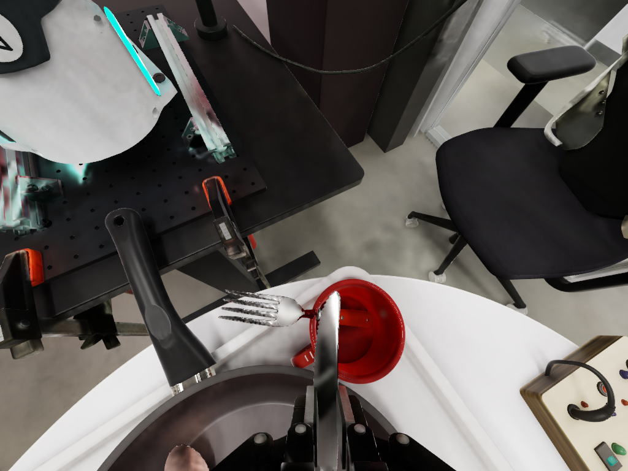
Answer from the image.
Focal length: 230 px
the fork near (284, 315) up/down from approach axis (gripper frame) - 2 inches up
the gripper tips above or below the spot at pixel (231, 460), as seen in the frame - above
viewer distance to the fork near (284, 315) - 8 inches
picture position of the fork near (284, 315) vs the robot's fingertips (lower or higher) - higher
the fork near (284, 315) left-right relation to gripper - left
